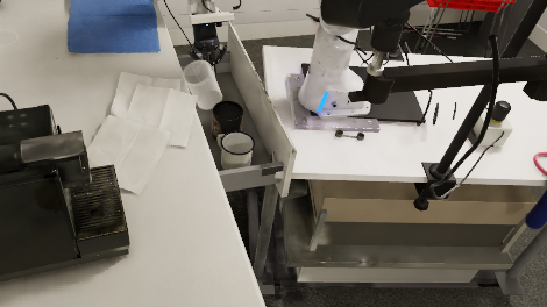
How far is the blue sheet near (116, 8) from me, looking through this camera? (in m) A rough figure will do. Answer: 1.5 metres
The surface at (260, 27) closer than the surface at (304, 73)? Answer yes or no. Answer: No
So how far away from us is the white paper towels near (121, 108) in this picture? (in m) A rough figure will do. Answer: 1.2 metres
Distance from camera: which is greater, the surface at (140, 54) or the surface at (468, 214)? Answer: The surface at (468, 214)
